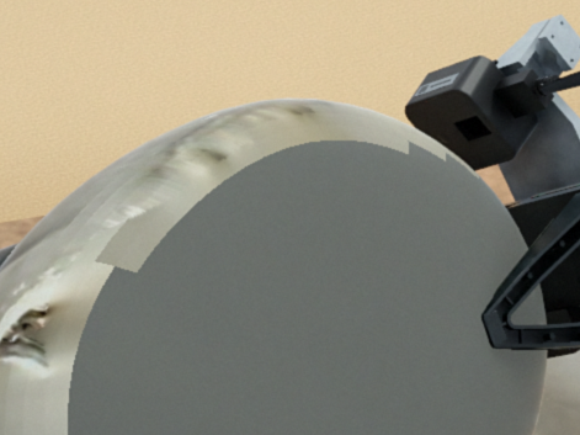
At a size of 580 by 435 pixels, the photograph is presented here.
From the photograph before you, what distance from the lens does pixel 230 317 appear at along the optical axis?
862 mm

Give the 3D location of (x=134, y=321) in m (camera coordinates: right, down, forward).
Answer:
(-0.055, 0.037, 0.844)

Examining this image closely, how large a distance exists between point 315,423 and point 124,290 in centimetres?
8.9

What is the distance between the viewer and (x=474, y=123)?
1048 millimetres

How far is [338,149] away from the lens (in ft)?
3.008

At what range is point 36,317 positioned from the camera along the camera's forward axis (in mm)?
840

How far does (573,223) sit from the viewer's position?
3.152 feet

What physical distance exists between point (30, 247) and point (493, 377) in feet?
0.640

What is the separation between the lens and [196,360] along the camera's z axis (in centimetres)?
85.0

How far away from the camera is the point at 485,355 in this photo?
93.9 cm

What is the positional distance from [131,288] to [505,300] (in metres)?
0.175

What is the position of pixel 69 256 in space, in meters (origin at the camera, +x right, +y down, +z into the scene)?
(-0.079, 0.014, 0.854)

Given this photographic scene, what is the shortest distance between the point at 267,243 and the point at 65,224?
0.245ft

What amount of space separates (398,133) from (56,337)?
18.5 centimetres

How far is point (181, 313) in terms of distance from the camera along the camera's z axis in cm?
85.2

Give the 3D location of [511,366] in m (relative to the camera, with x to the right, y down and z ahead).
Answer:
(0.088, 0.059, 0.951)

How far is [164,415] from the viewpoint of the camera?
839 millimetres
